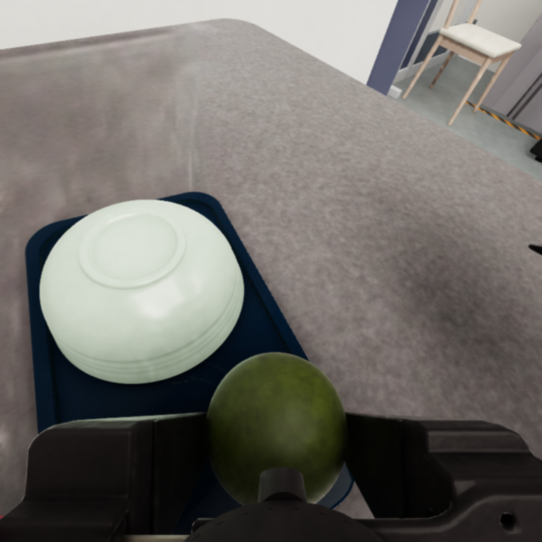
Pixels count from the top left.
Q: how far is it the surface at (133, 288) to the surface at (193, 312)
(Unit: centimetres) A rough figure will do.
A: They're about 3 centimetres apart.
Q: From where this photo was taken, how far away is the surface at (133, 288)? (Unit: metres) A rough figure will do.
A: Maybe 0.15 metres.
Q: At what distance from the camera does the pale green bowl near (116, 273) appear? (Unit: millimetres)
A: The camera is 155 millimetres from the pale green bowl near (116, 273).
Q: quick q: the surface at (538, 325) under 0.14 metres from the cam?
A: No.
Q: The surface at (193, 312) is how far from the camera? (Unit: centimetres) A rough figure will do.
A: Maybe 16 centimetres.
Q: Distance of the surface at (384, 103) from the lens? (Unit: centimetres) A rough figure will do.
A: It's 46 centimetres away.
